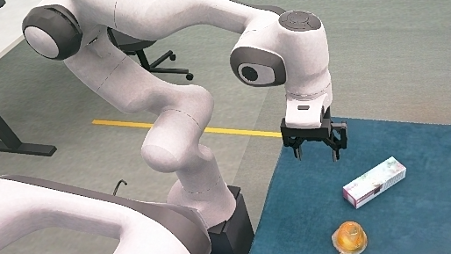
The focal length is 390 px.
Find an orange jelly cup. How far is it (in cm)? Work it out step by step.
Pixel: (354, 235)
Opposite edges: (339, 228), (362, 251)
Size in pixels = sqrt((362 - 339)^2 + (251 - 228)^2) = 33 px
Physical size: about 8.5 cm
Distance = focal length * physical size / size in pixels = 390 * 8.5 / 33 = 100.5 cm
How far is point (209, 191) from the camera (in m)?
1.065
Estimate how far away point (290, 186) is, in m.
1.217
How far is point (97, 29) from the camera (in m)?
0.800
